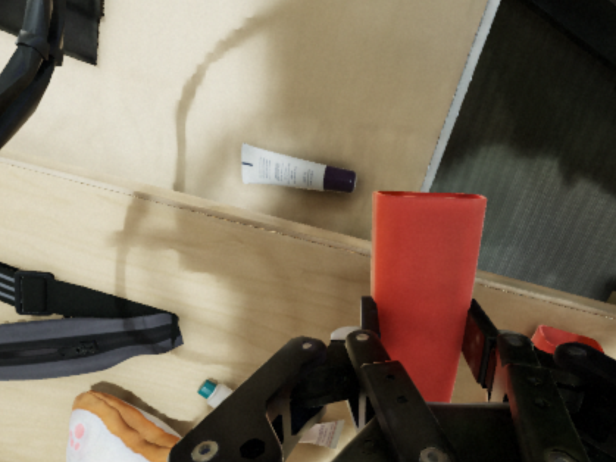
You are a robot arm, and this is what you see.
In this wrist-cam shot, is the black belt bag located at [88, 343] on the left or the right side of the fingers?
left
what's the forward distance to the white tube located at [284, 174] from the fingertips along the gripper's axis
around 10.6 centimetres
How far do the fingertips need to slide left or right to match up with the white tube located at [284, 174]?
left: 8.1 centimetres
What's the z-distance of the black belt bag from the camera?
around 22.0 centimetres
